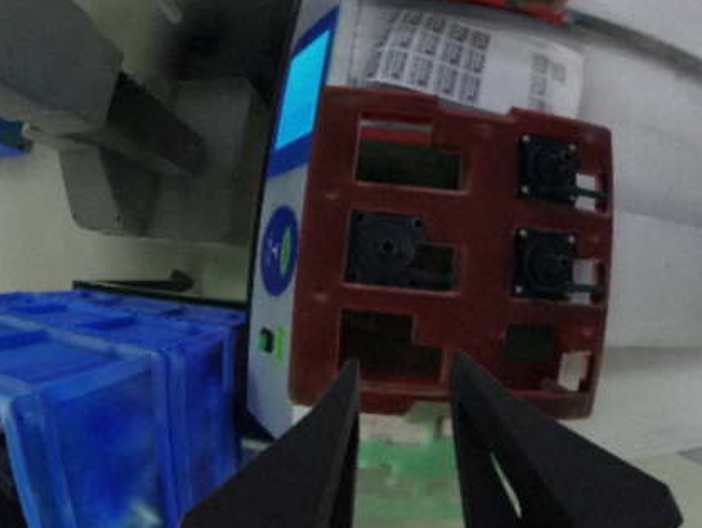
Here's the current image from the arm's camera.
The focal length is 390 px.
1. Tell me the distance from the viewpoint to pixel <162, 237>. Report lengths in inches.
Maybe 41.3 inches.
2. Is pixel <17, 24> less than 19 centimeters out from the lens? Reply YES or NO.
NO
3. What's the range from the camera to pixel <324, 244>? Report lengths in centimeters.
Around 23.1 centimeters.
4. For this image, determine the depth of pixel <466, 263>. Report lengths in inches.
About 8.8 inches from the camera.
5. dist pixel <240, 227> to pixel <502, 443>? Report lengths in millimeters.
They're about 1124 millimeters apart.
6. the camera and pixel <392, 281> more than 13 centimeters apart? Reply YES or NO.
YES
